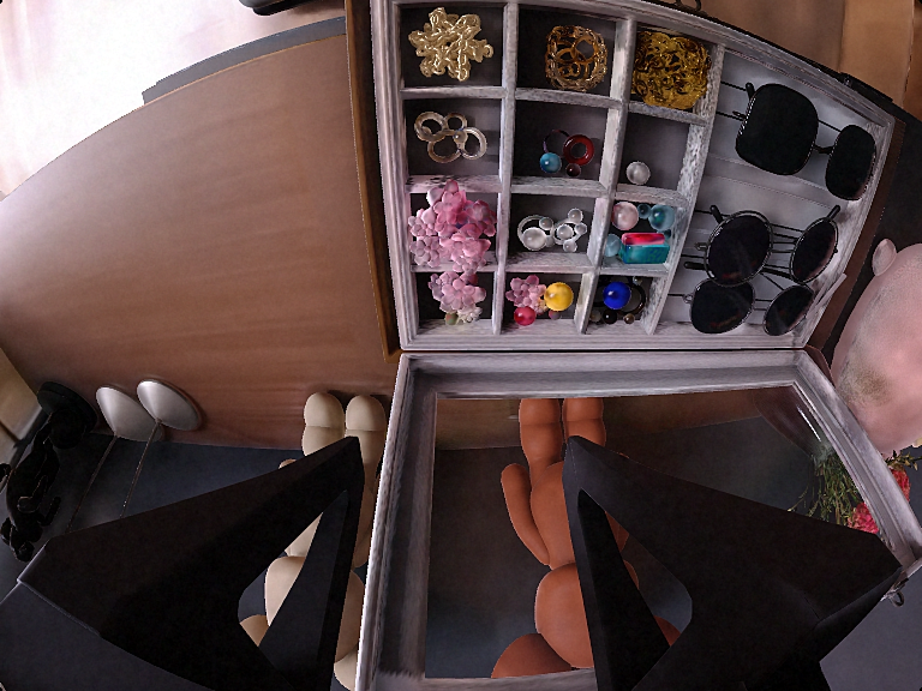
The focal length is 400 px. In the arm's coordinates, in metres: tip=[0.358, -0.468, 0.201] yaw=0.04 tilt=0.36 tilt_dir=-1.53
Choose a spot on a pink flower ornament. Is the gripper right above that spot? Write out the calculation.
Pink flower ornament: pixel (448, 215)
Going straight down, the gripper lands at: (461, 240)
Error right in the image ≈ -0.006 m
Error up in the image ≈ 0.014 m
Image right, in the arm's axes = (cos(yaw), sin(yaw)) = (cos(0.04), sin(0.04)) = (0.999, 0.040)
Image up, in the arm's axes = (-sin(yaw), cos(yaw)) = (-0.040, 0.999)
Move = error right · image right + error up · image up = -0.006 · (0.999, 0.040) + 0.014 · (-0.040, 0.999) = (-0.007, 0.014) m
Goal = tip + move = (0.358, -0.468) + (-0.007, 0.014) = (0.351, -0.454) m
Distance to move = √((-0.007)² + 0.014²) = 0.016 m
Lined up (within 0.02 m)? 0.016 < 0.02, so yes
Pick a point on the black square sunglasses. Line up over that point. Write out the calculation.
Black square sunglasses: pixel (772, 134)
Going straight down, the gripper lands at: (461, 240)
Error right in the image ≈ 0.162 m
Error up in the image ≈ 0.077 m
Image right, in the arm's axes = (cos(yaw), sin(yaw)) = (cos(0.04), sin(0.04)) = (0.999, 0.040)
Image up, in the arm's axes = (-sin(yaw), cos(yaw)) = (-0.040, 0.999)
Move = error right · image right + error up · image up = 0.162 · (0.999, 0.040) + 0.077 · (-0.040, 0.999) = (0.159, 0.083) m
Goal = tip + move = (0.358, -0.468) + (0.159, 0.083) = (0.517, -0.385) m
Distance to move = √(0.159² + 0.083²) = 0.179 m
Lined up already (within 0.02 m)? 0.179 ≥ 0.02, so no
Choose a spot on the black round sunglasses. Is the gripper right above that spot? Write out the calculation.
Black round sunglasses: pixel (735, 251)
Going straight down, the gripper lands at: (461, 240)
Error right in the image ≈ 0.158 m
Error up in the image ≈ 0.004 m
Image right, in the arm's axes = (cos(yaw), sin(yaw)) = (cos(0.04), sin(0.04)) = (0.999, 0.040)
Image up, in the arm's axes = (-sin(yaw), cos(yaw)) = (-0.040, 0.999)
Move = error right · image right + error up · image up = 0.158 · (0.999, 0.040) + 0.004 · (-0.040, 0.999) = (0.158, 0.010) m
Goal = tip + move = (0.358, -0.468) + (0.158, 0.010) = (0.516, -0.458) m
Distance to move = √(0.158² + 0.010²) = 0.158 m
Lined up (within 0.02 m)? 0.158 ≥ 0.02, so no
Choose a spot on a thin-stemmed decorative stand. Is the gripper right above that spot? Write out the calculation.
Thin-stemmed decorative stand: pixel (166, 397)
Going straight down, the gripper lands at: (461, 240)
Error right in the image ≈ -0.345 m
Error up in the image ≈ -0.203 m
Image right, in the arm's axes = (cos(yaw), sin(yaw)) = (cos(0.04), sin(0.04)) = (0.999, 0.040)
Image up, in the arm's axes = (-sin(yaw), cos(yaw)) = (-0.040, 0.999)
Move = error right · image right + error up · image up = -0.345 · (0.999, 0.040) + (-0.203) · (-0.040, 0.999) = (-0.337, -0.217) m
Goal = tip + move = (0.358, -0.468) + (-0.337, -0.217) = (0.021, -0.685) m
Distance to move = √((-0.337)² + (-0.217)²) = 0.401 m
Lined up (within 0.02 m)? 0.401 ≥ 0.02, so no
